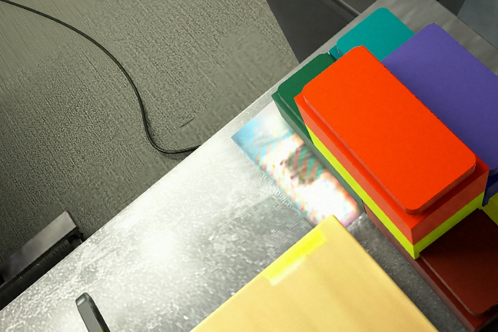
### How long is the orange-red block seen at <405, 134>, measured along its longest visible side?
19.6 centimetres

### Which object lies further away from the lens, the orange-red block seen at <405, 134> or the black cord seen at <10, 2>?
The black cord

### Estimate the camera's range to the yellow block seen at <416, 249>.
68.0 centimetres

